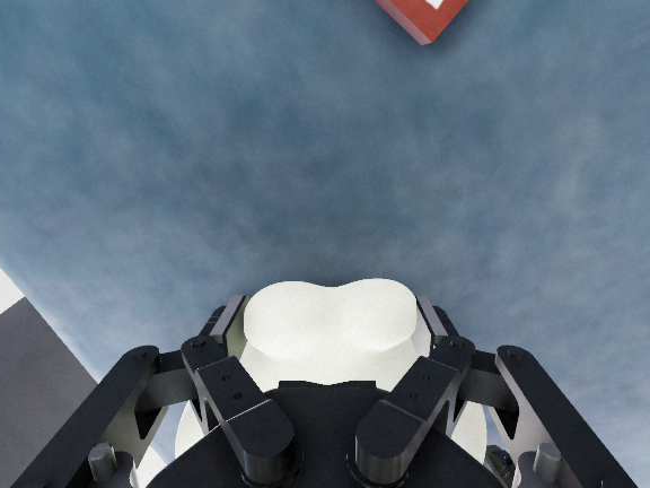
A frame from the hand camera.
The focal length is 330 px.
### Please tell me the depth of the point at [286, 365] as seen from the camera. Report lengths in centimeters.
16.3

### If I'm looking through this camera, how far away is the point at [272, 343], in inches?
5.9

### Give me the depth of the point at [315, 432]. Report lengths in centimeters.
8.7

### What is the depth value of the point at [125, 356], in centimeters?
11.8

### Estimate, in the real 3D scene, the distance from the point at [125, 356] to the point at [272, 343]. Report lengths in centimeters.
5.6

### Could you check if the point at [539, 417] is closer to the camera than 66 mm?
No

